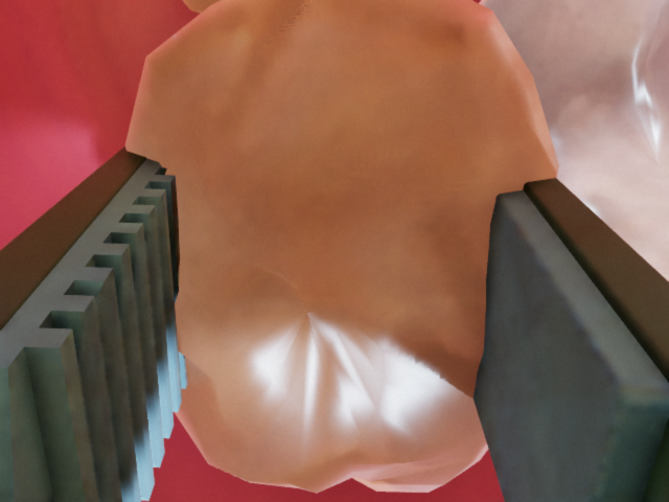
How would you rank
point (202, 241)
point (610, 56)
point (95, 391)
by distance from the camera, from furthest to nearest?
point (610, 56)
point (202, 241)
point (95, 391)

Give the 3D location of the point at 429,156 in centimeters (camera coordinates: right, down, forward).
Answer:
(0.9, -0.9, 6.1)

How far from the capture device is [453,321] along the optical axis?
0.07m

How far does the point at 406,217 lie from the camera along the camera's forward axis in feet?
0.21

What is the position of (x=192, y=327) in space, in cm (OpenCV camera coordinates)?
(-1.4, 0.8, 6.7)

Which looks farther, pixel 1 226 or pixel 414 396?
pixel 1 226

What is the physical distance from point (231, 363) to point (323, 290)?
0.01m

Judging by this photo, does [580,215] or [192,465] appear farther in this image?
[192,465]

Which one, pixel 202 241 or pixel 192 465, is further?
pixel 192 465

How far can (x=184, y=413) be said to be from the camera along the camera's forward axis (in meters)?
0.08

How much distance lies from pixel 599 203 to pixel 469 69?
0.06 metres

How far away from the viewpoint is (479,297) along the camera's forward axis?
6.7 cm

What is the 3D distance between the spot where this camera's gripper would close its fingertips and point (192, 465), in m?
0.04

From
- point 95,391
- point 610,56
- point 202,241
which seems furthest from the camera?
point 610,56

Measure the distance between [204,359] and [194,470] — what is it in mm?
39

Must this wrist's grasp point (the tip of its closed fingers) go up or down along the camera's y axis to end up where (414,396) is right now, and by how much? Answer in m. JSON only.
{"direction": "down", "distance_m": 0.018}

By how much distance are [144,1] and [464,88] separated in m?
0.08

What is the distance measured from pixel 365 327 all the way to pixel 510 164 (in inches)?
0.86

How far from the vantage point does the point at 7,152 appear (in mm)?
103

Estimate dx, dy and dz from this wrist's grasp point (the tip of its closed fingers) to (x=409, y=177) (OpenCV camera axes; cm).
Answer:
(0.8, -0.5, -2.1)

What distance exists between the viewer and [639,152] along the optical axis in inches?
3.72

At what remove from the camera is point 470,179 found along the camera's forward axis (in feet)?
0.21

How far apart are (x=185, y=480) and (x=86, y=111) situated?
6.6cm

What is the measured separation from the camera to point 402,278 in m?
0.07

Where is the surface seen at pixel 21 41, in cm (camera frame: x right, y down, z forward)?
(-5.1, -3.4, 10.8)

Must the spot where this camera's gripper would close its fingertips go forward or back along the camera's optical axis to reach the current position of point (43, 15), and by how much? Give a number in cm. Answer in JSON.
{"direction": "forward", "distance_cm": 2.8}

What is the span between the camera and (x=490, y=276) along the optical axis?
0.07 m
